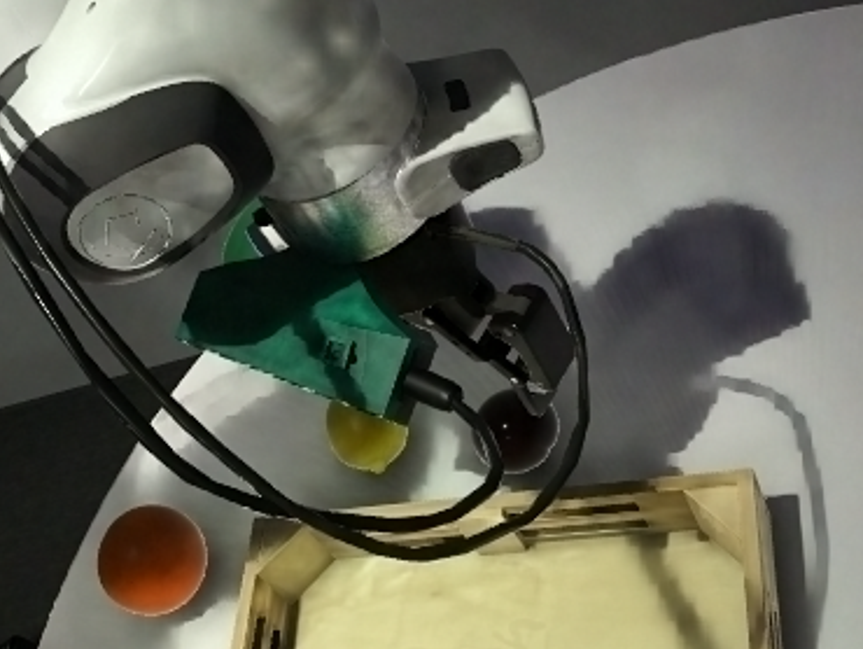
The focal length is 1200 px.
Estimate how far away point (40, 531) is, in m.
1.955
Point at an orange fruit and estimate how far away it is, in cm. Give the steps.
Position in the image: (150, 568)
Edge pixels: (152, 504), (152, 616)
Size in the image = 616 - 504 = 112 px
Real size ~ 7.0 cm
Depth = focal length * real size / size in the image = 1200 * 7.0 / 112 = 75.0 cm
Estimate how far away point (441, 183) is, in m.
0.529
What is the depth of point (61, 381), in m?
2.080
